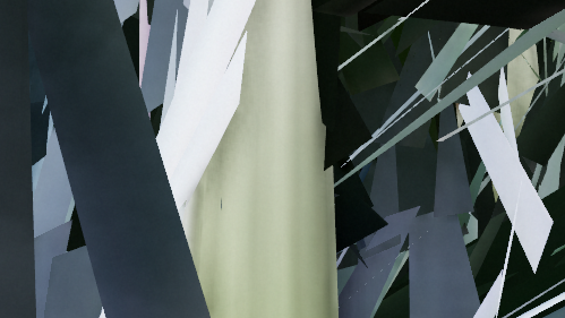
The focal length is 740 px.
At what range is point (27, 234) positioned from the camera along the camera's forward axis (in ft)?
0.236

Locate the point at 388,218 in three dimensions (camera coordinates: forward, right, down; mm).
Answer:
(117, 17, 10)

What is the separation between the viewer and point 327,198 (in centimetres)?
9.8

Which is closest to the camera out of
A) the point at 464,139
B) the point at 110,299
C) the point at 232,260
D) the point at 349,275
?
the point at 110,299

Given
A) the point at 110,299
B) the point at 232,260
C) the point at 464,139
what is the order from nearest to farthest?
the point at 110,299
the point at 232,260
the point at 464,139

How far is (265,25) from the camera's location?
0.347 feet

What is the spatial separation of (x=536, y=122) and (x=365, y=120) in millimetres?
35

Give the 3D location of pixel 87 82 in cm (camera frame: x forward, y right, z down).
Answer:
(8.7, -2.3, -0.9)

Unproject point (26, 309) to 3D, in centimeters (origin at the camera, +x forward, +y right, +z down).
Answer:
(6.6, -2.3, 1.3)

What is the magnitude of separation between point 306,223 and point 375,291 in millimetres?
26

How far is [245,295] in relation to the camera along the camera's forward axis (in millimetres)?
87

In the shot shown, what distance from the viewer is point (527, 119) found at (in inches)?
5.81

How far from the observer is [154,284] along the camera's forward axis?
0.067 m

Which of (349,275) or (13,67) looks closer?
(13,67)

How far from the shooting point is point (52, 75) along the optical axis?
3.56 inches

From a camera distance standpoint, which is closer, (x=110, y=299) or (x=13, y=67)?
(x=110, y=299)

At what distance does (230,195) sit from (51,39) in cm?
3.0

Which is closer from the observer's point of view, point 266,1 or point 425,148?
point 266,1

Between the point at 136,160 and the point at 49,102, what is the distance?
1.8cm

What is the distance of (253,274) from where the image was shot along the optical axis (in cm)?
8.8

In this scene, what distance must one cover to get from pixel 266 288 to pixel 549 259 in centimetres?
4.8

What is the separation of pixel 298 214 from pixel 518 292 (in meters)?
0.040

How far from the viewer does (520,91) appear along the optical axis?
153mm
